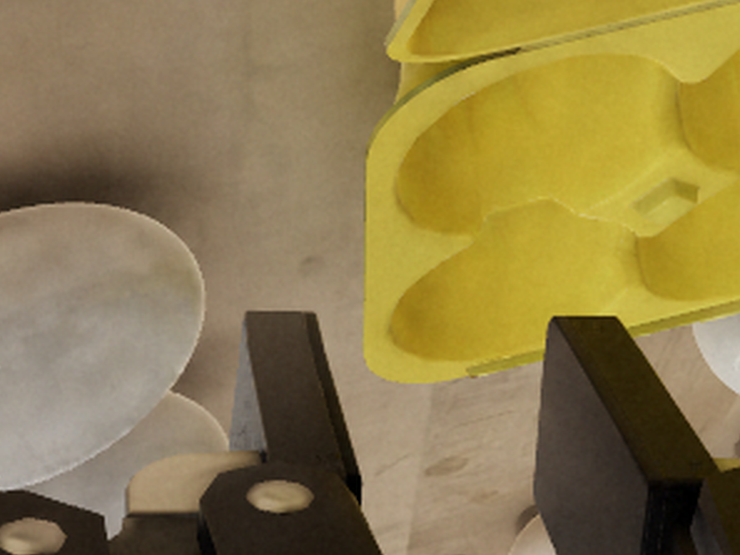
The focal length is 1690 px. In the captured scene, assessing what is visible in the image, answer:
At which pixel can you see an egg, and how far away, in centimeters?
(46, 299), 26.7 centimeters

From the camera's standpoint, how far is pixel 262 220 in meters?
0.321

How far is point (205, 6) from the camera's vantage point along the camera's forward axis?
259 millimetres

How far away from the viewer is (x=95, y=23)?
254 millimetres

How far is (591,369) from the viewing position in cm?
15.9

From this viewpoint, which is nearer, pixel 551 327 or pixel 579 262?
pixel 551 327

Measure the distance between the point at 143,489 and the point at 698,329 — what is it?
0.821 ft

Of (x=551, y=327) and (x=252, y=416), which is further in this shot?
(x=551, y=327)

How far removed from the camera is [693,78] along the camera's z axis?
26.0 centimetres

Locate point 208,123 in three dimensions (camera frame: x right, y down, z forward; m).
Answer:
(-0.028, -0.026, 0.287)

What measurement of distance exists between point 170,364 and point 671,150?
0.292 feet

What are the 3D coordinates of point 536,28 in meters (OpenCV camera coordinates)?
(0.023, -0.034, 0.235)

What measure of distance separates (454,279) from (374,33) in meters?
0.066

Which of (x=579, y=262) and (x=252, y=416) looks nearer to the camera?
(x=252, y=416)

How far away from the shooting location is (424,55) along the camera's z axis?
227 millimetres

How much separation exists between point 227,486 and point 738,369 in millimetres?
252

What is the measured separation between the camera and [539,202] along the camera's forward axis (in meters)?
0.325

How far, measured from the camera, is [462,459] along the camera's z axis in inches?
18.25
